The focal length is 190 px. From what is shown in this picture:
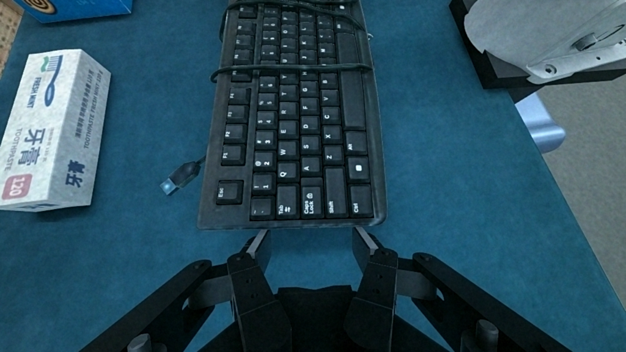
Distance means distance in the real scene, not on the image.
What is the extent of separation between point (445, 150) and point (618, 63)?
27.9 cm

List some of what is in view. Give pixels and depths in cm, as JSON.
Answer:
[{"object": "white toothpaste box", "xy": [59, 84], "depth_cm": 21.5}, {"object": "black keyboard", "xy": [296, 154], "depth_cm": 15.2}]

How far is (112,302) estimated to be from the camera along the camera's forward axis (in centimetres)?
18.9

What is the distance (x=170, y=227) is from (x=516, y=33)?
480mm

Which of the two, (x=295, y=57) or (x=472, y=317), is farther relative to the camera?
(x=295, y=57)

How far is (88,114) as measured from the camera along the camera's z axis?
0.228 meters

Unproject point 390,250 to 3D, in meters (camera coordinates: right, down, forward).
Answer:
(0.042, 0.041, 0.102)

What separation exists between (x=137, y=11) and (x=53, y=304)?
0.413 metres

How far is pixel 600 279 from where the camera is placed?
7.94 inches

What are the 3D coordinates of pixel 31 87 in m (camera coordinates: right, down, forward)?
(-0.323, -0.102, 0.213)

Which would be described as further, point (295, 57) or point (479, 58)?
point (479, 58)

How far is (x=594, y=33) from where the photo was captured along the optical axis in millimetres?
218

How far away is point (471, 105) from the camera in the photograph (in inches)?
10.25

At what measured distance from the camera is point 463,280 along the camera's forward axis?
3.09 inches

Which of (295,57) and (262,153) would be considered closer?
(262,153)

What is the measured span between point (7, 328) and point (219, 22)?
0.436 meters

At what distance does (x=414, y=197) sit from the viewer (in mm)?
224

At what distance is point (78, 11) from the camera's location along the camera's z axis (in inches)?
11.23
